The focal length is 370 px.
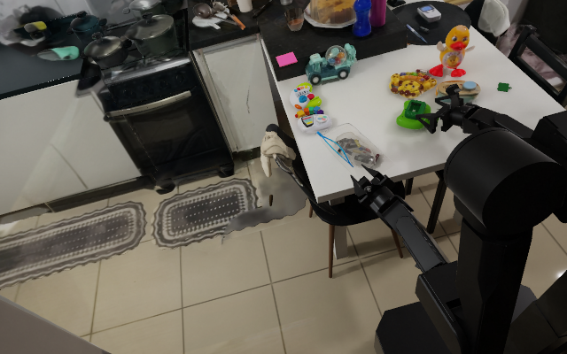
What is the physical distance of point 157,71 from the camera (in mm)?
1753

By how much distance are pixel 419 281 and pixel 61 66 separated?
5.847 ft

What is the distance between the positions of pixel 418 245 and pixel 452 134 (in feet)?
1.751

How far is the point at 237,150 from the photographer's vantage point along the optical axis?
7.608 ft

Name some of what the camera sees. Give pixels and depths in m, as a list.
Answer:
- yellow lion toy (406, 81): 1.372 m
- teal toy mixer truck (339, 70): 1.457 m
- green frog toy (408, 121): 1.228 m
- beige cloth (271, 147): 1.267 m
- yellow duck toy (447, 54): 1.337 m
- white cloth (484, 24): 1.702 m

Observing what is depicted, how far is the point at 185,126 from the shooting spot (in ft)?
6.604

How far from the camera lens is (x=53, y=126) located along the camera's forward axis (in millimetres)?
1839

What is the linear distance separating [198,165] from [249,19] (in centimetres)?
91.2

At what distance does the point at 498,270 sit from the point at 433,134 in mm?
737

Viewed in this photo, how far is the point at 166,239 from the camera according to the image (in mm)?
2100

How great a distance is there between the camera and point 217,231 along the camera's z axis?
2.080 metres

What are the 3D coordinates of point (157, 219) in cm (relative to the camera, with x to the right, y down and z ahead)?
(-74.8, 25.0, 220.3)

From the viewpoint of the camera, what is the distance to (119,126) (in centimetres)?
191.6

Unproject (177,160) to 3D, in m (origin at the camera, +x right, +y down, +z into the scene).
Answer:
(-0.625, -0.097, 2.193)

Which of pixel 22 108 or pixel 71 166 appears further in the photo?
pixel 71 166

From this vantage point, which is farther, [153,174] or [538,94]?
[153,174]

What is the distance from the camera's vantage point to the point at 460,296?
67.4cm

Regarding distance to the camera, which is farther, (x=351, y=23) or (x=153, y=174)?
(x=153, y=174)
